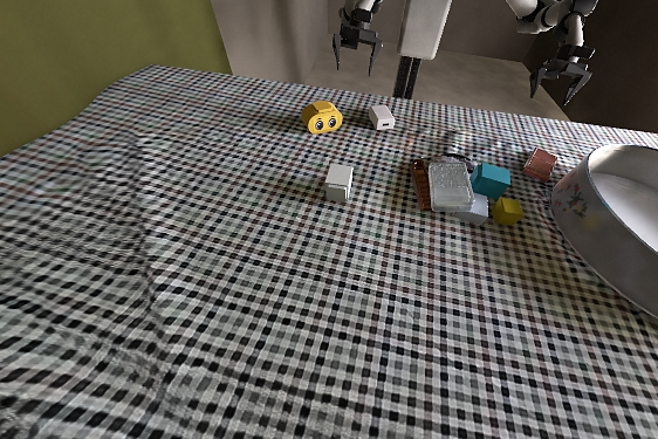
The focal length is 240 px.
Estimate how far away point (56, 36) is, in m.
0.361
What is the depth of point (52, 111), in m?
0.357
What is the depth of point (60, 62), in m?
0.364
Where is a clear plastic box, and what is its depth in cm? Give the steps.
Location: (461, 199)
Endpoints: (429, 188), (470, 185)
Span in the image = sqrt((470 - 429)^2 + (188 - 185)^2) = 41 px
Actual span: about 5.4 cm
Distance = focal length * actual span / span in the image = 240 * 5.4 / 41 = 31.6 cm
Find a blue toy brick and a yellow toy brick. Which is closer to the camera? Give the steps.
Blue toy brick: at (488, 178), depth: about 32.6 cm
Yellow toy brick: at (314, 118), depth: about 40.1 cm
Comparison: 32.6 < 40.1
Closer to the camera: blue toy brick
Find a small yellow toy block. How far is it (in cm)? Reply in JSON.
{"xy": [512, 211], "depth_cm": 32.7}
